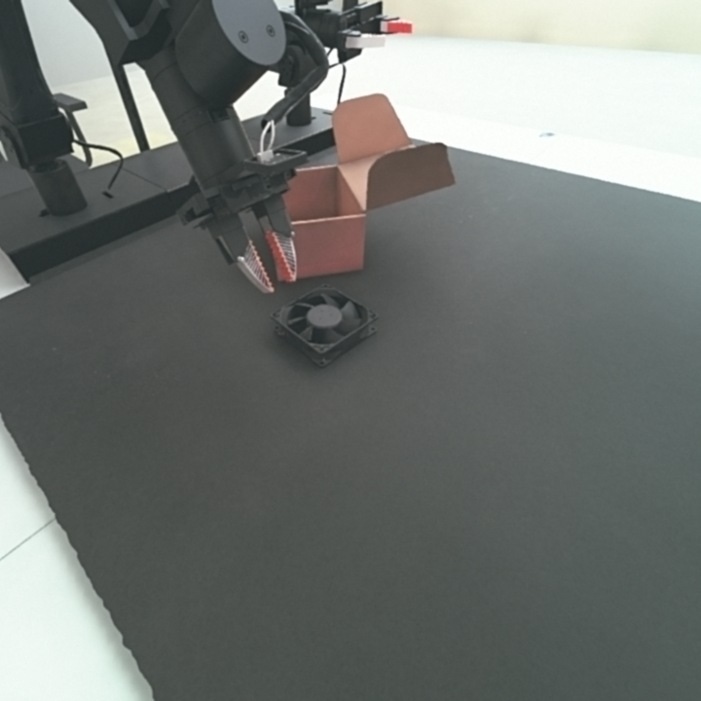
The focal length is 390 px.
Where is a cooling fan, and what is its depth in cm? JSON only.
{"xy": [326, 327], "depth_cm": 44.0}
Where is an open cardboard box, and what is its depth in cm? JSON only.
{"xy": [374, 155], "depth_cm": 61.1}
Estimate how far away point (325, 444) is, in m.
0.363
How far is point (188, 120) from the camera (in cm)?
31.1
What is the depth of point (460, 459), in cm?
34.7
